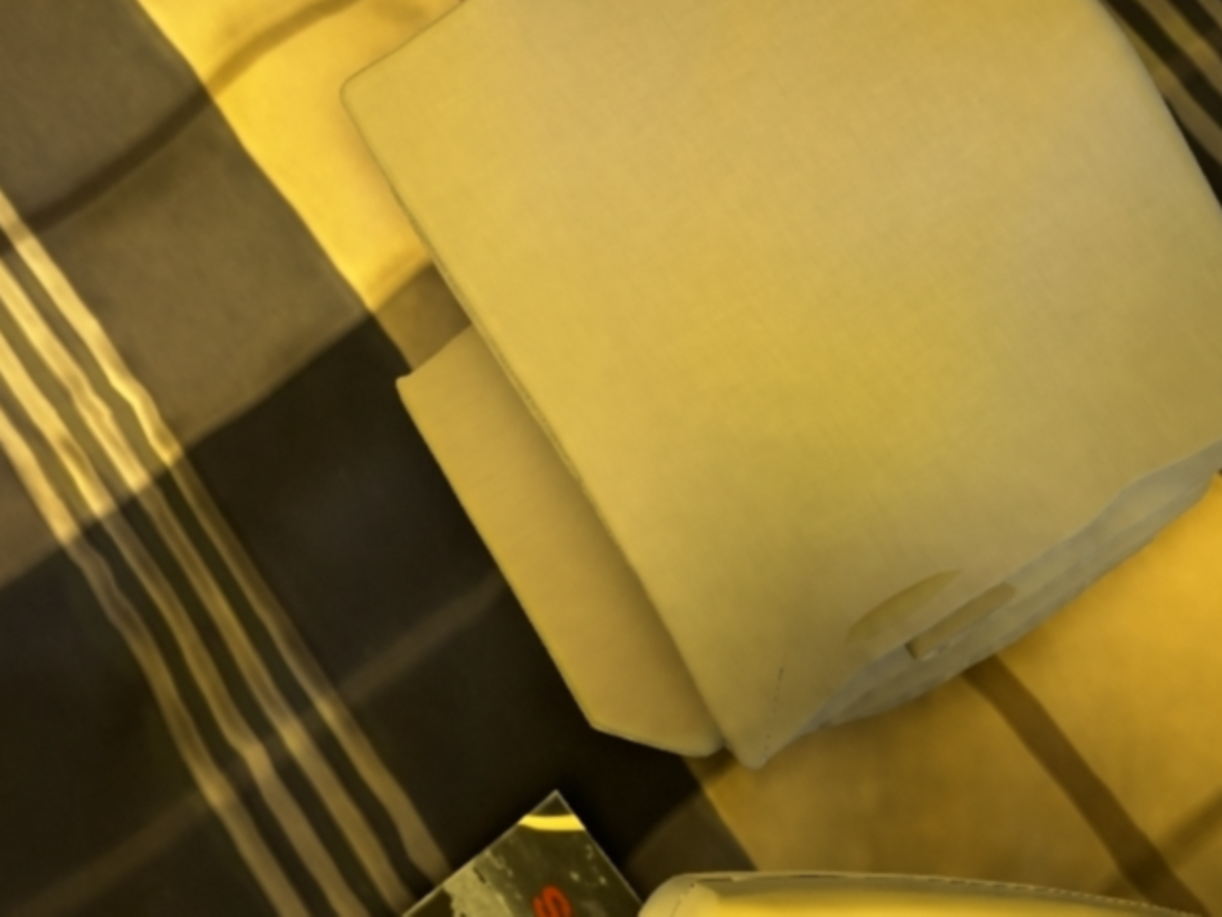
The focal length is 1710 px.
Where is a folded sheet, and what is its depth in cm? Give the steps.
Location: (948, 205)
Opposite edges: (545, 435), (1147, 71)
Apparent span = √((1147 - 545)² + (435 - 71)²) = 703 px
Real span ≈ 17.3 cm
Distance from the camera = focal length · real span / apparent span = 1710 · 17.3 / 703 = 42.1 cm
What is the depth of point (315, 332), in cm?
43.8
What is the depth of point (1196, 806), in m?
0.40
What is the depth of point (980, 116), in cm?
42.6
